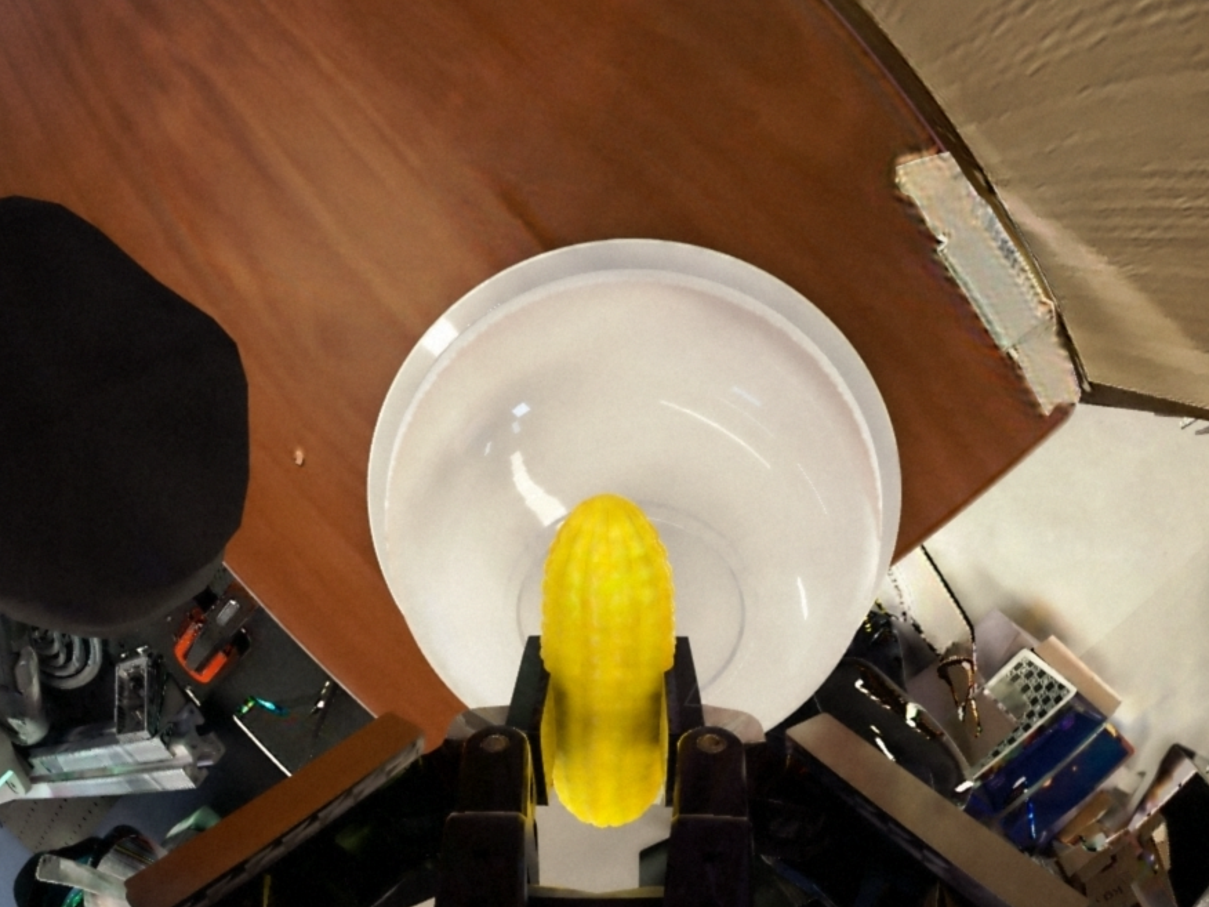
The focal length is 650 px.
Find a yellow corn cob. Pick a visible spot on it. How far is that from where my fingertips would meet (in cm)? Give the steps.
Where the fingertips would meet: at (608, 669), depth: about 15.3 cm
Yellow corn cob: at (602, 718), depth: about 12.9 cm
Forward = object depth - fingertip depth = 12.9 - 15.3 = -2.4 cm
Right of the fingertips: about -0.1 cm
Down from the fingertips: about 0.4 cm
Total distance = sqrt(forward^2 + right^2 + down^2) = sqrt((-2.4)^2 + (-0.1)^2 + 0.4^2) = 2.4 cm
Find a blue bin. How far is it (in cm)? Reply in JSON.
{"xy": [1012, 764], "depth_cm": 109.9}
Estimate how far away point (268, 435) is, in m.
0.23
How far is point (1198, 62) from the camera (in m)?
0.08
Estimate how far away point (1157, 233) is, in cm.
13.5
